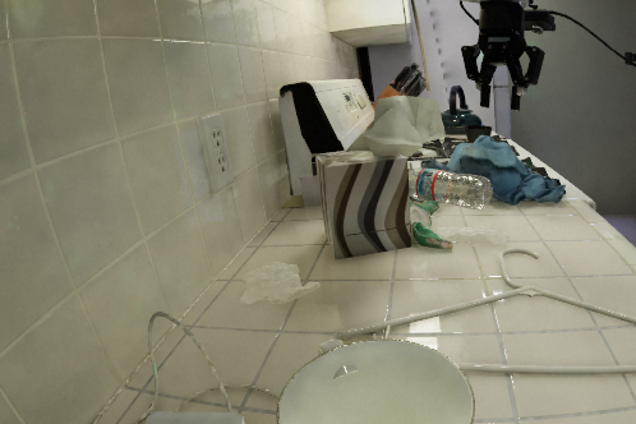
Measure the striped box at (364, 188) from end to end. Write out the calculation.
Actual span: about 15.1 cm
Opposite edges: (360, 150), (373, 254)
Apparent span = sqrt((373 - 360)^2 + (254 - 150)^2) = 105 px
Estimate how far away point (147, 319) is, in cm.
38.0
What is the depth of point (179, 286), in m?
0.442
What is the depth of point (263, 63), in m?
0.687
